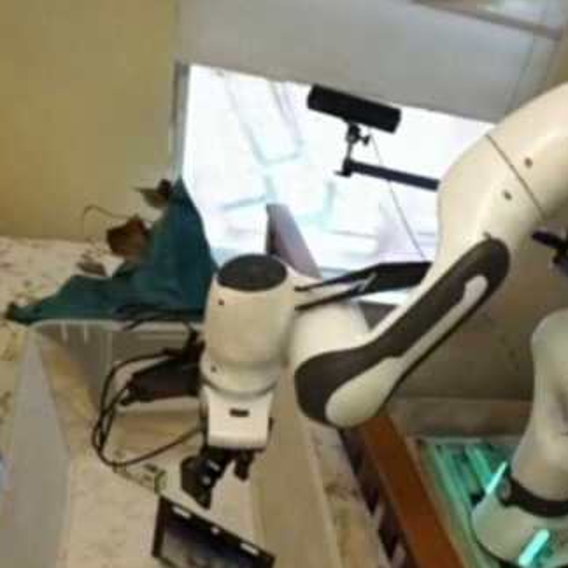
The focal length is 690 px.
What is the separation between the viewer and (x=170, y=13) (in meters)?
1.695

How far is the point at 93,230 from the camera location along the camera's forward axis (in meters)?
1.942

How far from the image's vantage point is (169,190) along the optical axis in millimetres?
1309

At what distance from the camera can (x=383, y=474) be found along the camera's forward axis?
1.105 m

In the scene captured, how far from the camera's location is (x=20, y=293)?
5.288 ft

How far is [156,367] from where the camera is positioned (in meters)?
0.836

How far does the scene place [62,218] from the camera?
1914 millimetres

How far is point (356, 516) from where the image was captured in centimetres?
106.8

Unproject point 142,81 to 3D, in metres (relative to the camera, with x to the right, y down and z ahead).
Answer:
(-0.304, -0.437, 1.763)

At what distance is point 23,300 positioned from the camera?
1.591 m

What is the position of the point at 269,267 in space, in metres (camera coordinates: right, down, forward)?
(-0.011, -0.010, 0.724)
